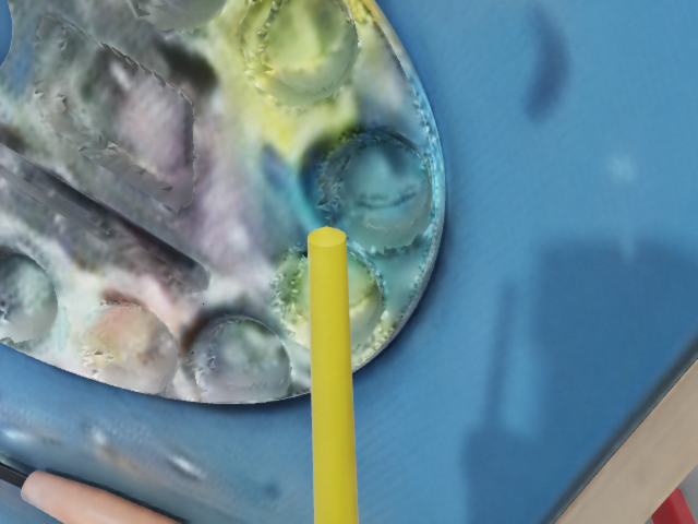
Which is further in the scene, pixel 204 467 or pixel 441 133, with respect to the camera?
pixel 204 467

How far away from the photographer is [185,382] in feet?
0.736

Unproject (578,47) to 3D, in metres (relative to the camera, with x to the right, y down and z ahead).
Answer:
(0.051, -0.048, 0.183)

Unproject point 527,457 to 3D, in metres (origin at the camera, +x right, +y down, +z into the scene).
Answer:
(0.046, 0.051, 0.215)

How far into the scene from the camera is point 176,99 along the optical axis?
0.208 metres

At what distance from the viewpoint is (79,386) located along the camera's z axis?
24.6 centimetres

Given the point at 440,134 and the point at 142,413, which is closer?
the point at 440,134

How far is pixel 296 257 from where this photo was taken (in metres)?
0.208

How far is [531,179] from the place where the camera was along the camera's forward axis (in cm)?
19.4

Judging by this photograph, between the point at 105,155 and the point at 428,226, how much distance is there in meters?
0.087

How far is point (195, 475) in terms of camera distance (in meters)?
0.245

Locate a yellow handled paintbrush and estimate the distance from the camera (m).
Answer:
(326, 488), 0.081 m

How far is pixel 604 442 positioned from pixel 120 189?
139mm

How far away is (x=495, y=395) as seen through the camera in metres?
0.213

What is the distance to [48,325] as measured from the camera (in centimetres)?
23.6

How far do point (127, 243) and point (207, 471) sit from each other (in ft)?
0.238

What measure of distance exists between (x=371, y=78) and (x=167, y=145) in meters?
0.059
